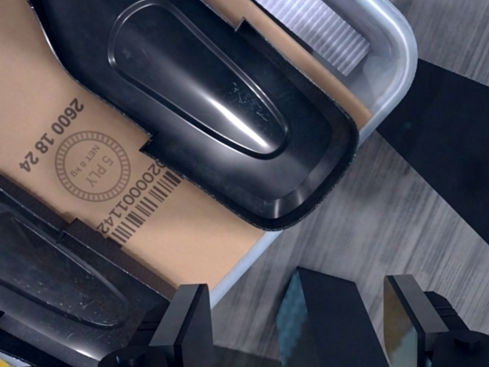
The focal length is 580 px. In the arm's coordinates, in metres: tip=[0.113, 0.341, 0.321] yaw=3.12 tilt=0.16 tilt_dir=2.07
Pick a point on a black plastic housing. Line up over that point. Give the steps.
Black plastic housing: at (205, 84)
Going straight down, the gripper lands at: (250, 78)
Error right in the picture ~ -0.040 m
Error up in the picture ~ -0.004 m
Picture right, in the arm's axes = (cos(yaw), sin(yaw)) = (cos(3.12), sin(3.12)) = (-1.000, 0.022)
Picture up, in the arm's axes = (-sin(yaw), cos(yaw)) = (-0.022, -1.000)
Move = error right * picture right + error up * picture up = -0.040 * (-1.000, 0.022) + (-0.004) * (-0.022, -1.000) = (0.040, 0.003) m
New position = tip + move = (0.113, 0.341) + (0.040, 0.003) = (0.153, 0.344) m
Length of the move = sqrt(0.040**2 + 0.003**2) = 0.040 m
Lined up to begin with (within 0.02 m)? 0.040 >= 0.02, so no
